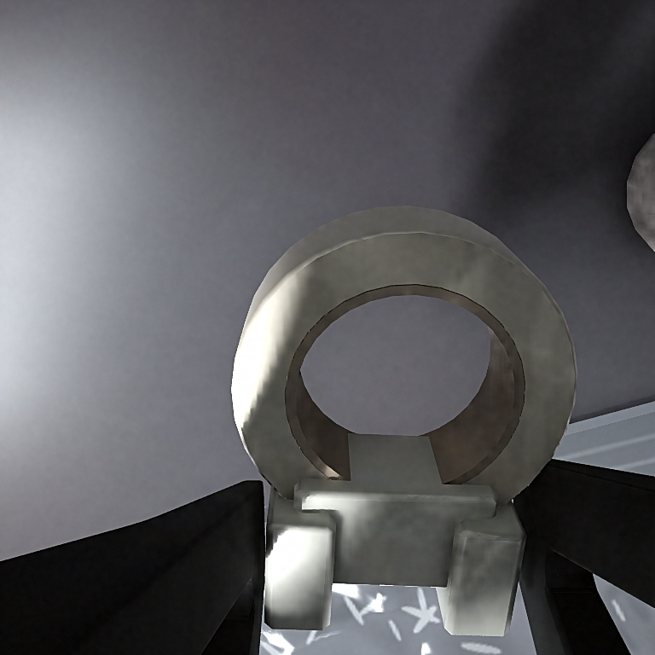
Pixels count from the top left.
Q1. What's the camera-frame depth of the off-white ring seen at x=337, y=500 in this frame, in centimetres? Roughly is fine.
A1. 8 centimetres

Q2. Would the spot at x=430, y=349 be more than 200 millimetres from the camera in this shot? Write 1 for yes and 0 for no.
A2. 0

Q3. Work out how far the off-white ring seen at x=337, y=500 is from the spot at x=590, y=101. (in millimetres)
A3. 104 millimetres

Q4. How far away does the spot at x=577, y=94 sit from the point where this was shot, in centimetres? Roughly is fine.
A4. 14 centimetres

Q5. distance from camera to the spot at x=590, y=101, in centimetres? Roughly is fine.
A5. 14 centimetres

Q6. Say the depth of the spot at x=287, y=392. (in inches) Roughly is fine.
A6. 3 inches

